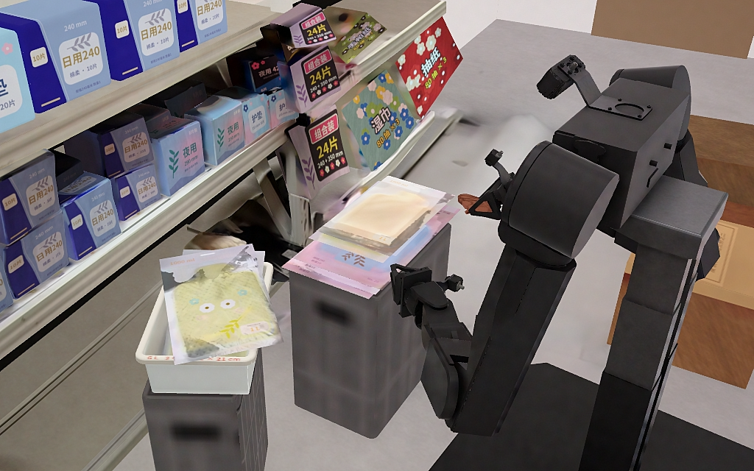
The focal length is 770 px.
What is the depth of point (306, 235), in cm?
217.5
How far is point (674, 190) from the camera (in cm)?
113.4
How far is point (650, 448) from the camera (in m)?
1.552
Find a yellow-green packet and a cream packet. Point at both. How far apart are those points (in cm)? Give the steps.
Yellow-green packet: at (205, 284), depth ~ 149.5 cm
Cream packet: at (386, 227), depth ~ 173.5 cm
Offset across the image ~ 37.3 cm
Depth offset = 173.5 - 149.5 = 24.0 cm
Distance = sqrt(offset across the image**2 + depth offset**2) = sqrt(37.3**2 + 24.0**2) = 44.4 cm
